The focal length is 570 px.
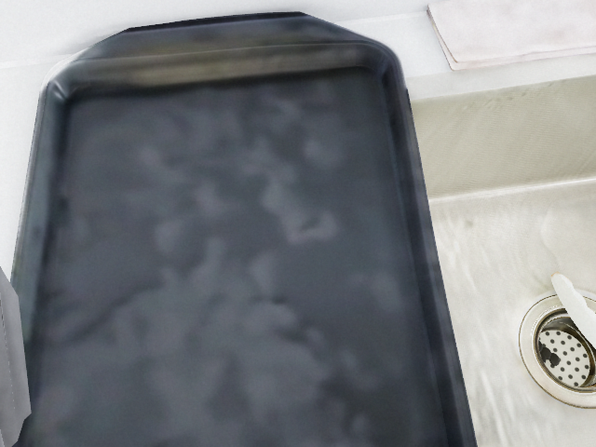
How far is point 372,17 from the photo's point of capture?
504mm

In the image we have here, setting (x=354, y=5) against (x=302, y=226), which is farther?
(x=354, y=5)

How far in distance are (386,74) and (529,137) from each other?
17.5 cm

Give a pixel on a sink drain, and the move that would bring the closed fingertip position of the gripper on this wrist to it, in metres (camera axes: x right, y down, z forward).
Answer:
[533, 321], offset (0.229, 0.082, 0.492)

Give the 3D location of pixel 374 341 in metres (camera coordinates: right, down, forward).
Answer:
(0.050, 0.076, 0.372)

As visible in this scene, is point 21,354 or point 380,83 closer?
point 21,354

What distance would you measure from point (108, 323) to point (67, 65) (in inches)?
8.44

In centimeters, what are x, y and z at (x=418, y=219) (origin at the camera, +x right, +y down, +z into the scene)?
(8.3, -0.3, 39.6)

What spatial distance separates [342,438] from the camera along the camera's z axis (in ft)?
1.134

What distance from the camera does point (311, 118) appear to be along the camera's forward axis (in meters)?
0.455

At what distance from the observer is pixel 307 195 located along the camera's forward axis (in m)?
0.424

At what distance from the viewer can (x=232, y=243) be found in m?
0.408

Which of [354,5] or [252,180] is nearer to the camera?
[252,180]

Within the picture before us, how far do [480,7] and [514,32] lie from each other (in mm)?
37

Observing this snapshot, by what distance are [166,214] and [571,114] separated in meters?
0.373

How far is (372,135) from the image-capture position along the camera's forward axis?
1.461 ft

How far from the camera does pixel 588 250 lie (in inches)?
23.59

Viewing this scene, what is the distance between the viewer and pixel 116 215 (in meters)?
0.420
